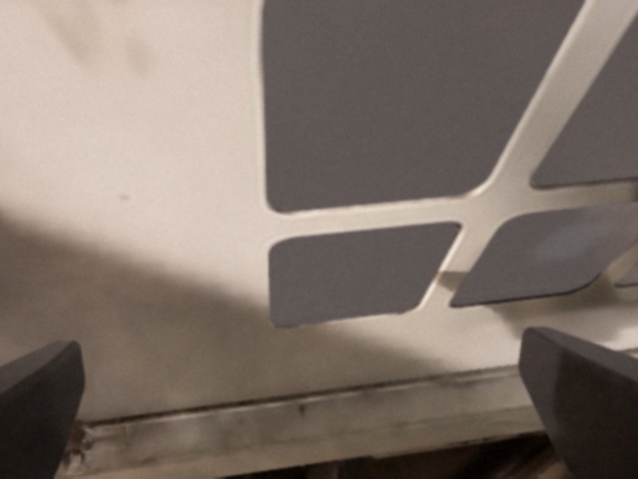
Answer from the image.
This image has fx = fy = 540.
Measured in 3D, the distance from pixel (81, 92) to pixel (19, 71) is 1.4 centimetres.
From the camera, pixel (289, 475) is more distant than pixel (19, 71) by 101.1 centimetres.
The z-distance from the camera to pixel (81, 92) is 12.8 centimetres.
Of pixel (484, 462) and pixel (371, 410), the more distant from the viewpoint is pixel (484, 462).
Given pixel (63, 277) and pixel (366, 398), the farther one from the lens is pixel (366, 398).
